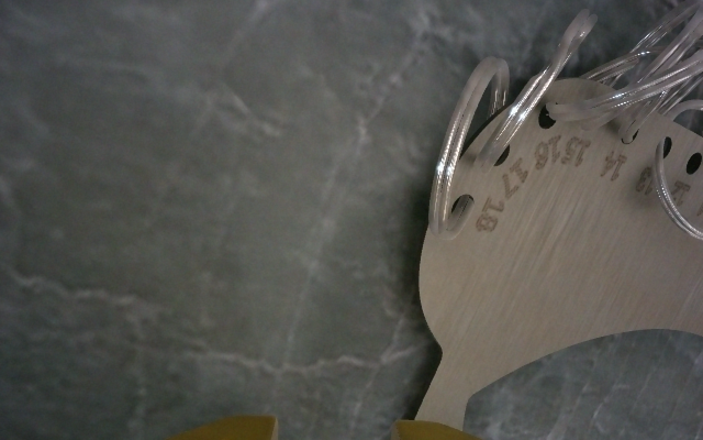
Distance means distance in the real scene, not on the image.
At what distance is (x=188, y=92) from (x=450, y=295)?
0.157 feet

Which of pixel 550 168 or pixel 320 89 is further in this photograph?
pixel 550 168

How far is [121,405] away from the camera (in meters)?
0.094

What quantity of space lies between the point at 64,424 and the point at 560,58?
0.068m

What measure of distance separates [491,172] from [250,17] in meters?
0.039

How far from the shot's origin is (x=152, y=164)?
8.5 cm

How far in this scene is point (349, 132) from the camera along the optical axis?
9.8 centimetres

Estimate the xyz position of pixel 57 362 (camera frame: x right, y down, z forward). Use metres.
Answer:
(-0.031, 0.015, 0.087)

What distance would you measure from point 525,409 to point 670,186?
0.045 meters

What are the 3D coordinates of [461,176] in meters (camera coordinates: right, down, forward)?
(0.014, -0.006, 0.105)

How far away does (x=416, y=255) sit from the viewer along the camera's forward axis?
112 mm

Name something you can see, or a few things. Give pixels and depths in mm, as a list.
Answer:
- metal keyring holder [590,264]: 129 mm

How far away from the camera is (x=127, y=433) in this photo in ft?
0.315

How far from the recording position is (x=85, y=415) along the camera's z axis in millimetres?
92

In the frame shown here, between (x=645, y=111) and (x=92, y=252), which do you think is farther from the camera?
(x=645, y=111)

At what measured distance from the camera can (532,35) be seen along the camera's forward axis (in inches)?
4.32

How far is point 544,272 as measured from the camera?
4.84 inches
